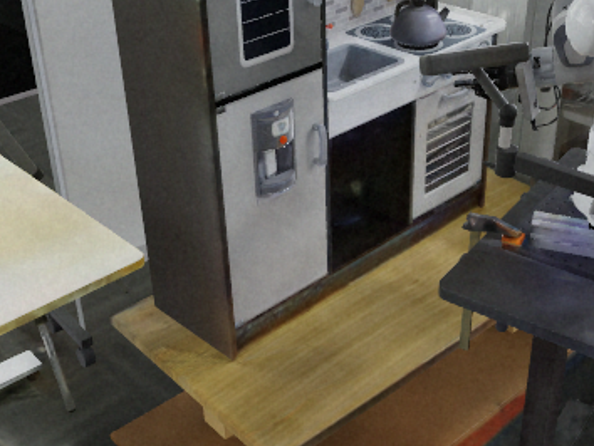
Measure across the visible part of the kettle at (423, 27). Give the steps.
True size ≈ 12.6 cm
Endpoints: (392, 22), (445, 31)
Size in pixels = √((445 - 392)² + (31 - 22)²) = 54 px
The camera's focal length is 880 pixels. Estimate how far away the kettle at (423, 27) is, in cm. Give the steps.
Depth = focal length · true size / size in pixels = 880 · 12.6 / 54 = 205.3 cm
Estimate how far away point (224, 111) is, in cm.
162.3
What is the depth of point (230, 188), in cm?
170.3
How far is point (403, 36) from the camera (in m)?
2.025
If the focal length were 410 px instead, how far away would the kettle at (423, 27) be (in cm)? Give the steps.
Depth = focal length · true size / size in pixels = 410 · 12.6 / 54 = 95.7 cm
